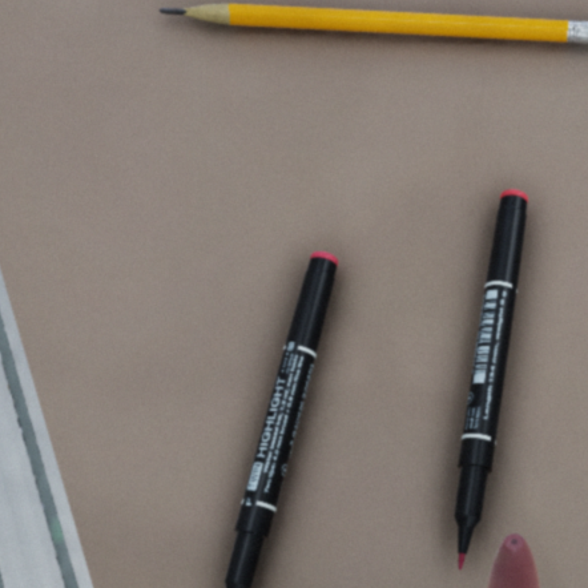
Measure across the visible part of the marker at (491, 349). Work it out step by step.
Real size: about 12.4 cm
Endpoints: (459, 569), (516, 190)
Size in the image = sqrt((516 - 459)^2 + (569 - 190)^2) = 383 px
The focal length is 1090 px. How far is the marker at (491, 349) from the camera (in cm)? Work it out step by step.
Depth = focal length * real size / size in the image = 1090 * 12.4 / 383 = 35.3 cm
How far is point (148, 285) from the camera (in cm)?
36.2
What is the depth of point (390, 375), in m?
0.349
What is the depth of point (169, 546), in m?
0.336
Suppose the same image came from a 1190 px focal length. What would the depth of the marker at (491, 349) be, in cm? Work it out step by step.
Depth = focal length * real size / size in the image = 1190 * 12.4 / 383 = 38.5 cm
